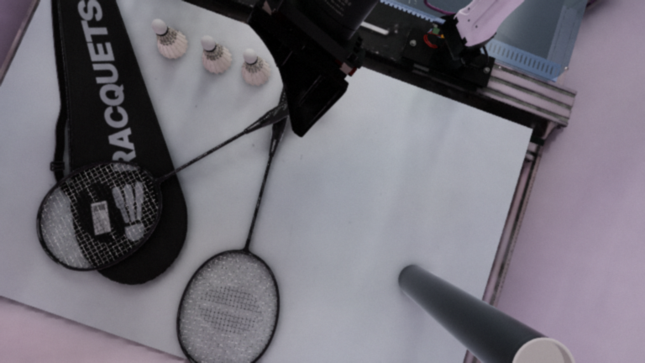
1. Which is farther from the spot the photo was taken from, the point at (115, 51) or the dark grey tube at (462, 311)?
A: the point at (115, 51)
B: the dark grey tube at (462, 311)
A
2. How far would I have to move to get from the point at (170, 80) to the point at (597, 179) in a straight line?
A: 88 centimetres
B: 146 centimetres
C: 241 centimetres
A
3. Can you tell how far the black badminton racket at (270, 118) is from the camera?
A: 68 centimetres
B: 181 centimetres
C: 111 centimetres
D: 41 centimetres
A
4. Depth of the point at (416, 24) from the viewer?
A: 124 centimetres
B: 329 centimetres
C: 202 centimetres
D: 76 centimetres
D
